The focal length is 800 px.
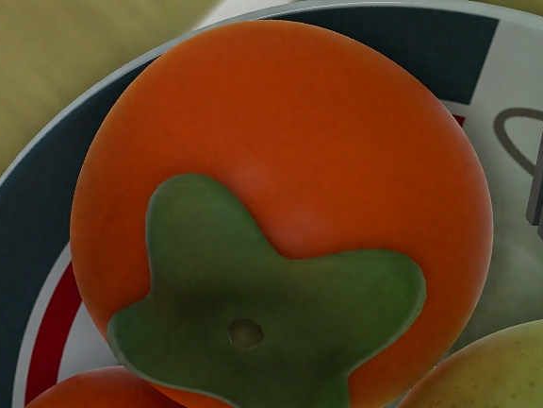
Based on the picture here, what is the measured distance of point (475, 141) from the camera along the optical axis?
0.16 m

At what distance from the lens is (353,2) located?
150 millimetres

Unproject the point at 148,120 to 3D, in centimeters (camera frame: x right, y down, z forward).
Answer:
(-1.8, -1.3, 12.0)

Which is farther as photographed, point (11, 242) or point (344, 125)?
point (11, 242)

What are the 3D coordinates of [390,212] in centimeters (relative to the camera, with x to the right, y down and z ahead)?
(1.7, 0.1, 11.5)

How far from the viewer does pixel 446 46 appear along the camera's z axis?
0.15 meters

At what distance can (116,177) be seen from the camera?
12.2cm

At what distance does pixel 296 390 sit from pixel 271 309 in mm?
15

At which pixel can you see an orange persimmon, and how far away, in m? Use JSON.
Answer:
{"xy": [285, 211], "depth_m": 0.112}

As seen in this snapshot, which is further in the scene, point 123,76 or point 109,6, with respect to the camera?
point 109,6

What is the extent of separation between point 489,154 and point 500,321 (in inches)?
1.42

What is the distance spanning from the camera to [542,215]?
0.10 meters

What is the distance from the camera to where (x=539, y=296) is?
170mm

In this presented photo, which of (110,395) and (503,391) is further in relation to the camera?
(110,395)

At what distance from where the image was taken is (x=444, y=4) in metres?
0.15

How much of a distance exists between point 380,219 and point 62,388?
7.8 centimetres

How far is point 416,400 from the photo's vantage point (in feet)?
0.45

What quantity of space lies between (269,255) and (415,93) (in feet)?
0.12
